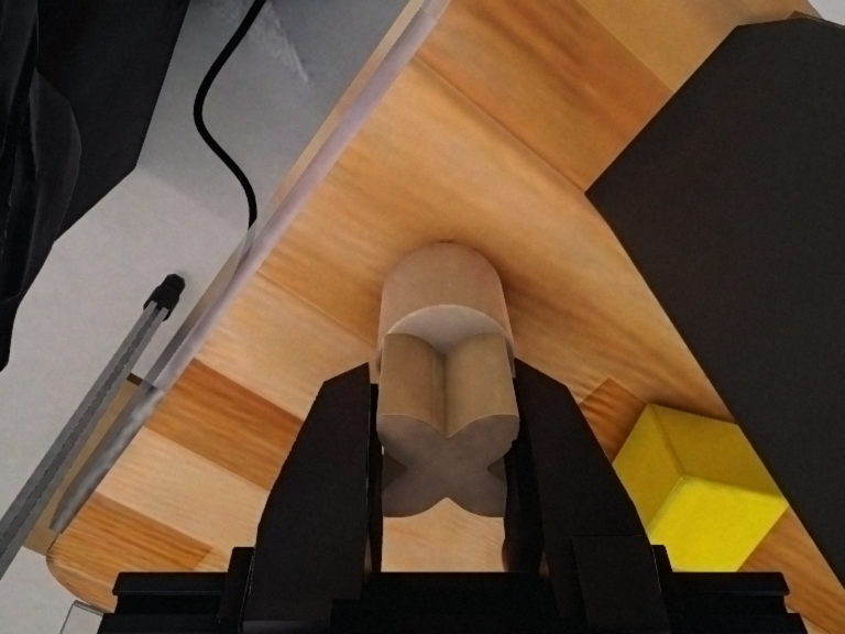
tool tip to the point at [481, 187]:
2.0 inches.
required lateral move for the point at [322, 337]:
Left.
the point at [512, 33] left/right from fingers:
0.5 inches to the right.
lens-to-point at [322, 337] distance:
6.7 inches.
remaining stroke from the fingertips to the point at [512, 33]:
1.9 inches.
